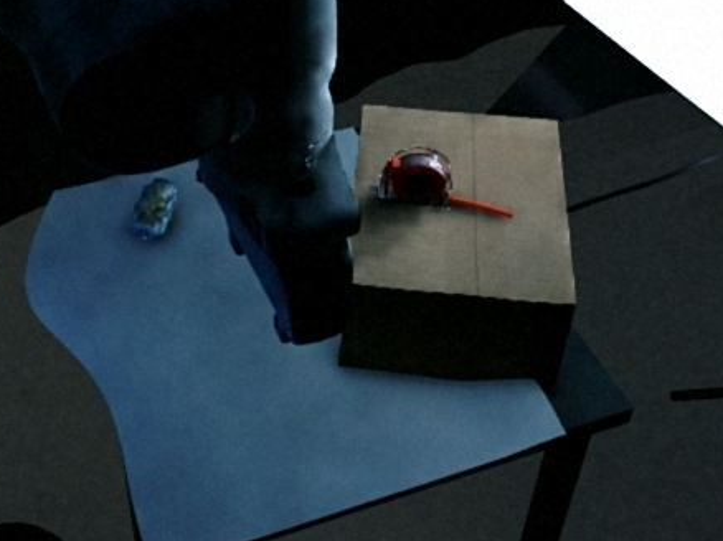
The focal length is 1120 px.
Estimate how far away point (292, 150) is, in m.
0.688
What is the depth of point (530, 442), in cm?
107.4
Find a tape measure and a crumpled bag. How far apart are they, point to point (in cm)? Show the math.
Tape measure: at (416, 172), depth: about 112.2 cm
Crumpled bag: at (160, 203), depth: about 129.3 cm
Gap across the image: about 27.0 cm
Depth gap = 129.3 - 112.2 = 17.1 cm
Total distance = sqrt(gap across the image^2 + depth gap^2) = sqrt(27.0^2 + 17.1^2) = 32.0 cm
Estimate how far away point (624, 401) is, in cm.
111.5
